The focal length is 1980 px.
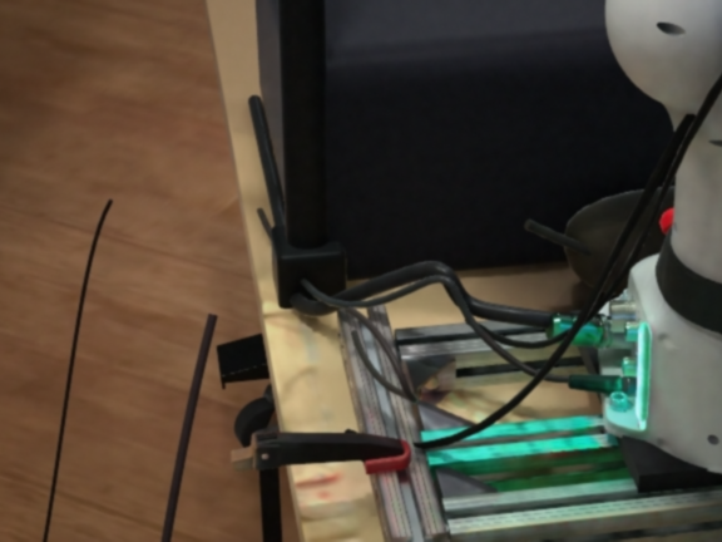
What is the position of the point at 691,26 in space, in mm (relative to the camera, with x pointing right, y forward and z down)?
(188, 1131, -139)

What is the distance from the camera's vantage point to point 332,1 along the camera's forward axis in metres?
1.605

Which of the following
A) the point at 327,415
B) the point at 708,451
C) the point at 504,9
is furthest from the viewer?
the point at 504,9

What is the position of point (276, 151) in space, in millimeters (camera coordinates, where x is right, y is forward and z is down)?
(-75, 1749, -106)

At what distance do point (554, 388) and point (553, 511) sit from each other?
7.52 inches

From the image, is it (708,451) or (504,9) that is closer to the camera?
(708,451)

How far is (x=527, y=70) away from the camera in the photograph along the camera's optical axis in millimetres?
1541

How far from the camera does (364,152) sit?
5.112 feet

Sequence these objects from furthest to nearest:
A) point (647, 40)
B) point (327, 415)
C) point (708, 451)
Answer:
point (327, 415) > point (708, 451) > point (647, 40)

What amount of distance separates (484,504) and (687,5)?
0.387 m

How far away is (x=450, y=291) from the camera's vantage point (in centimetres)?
143.4

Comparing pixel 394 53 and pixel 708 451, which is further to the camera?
pixel 394 53

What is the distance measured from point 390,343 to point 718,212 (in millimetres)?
327

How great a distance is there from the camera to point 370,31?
5.113ft

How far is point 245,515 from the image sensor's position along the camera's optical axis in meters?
2.509

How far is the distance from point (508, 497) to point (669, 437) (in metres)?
0.119

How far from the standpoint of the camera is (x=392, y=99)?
1.537m

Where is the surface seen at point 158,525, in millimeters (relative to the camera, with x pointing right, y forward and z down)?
(-255, 2494, 319)

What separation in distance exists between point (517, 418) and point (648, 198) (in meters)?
0.297

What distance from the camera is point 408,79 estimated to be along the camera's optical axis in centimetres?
153.1

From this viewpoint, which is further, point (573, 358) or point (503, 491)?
point (573, 358)

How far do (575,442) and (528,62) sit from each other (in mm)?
317

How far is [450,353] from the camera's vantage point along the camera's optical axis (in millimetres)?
1492
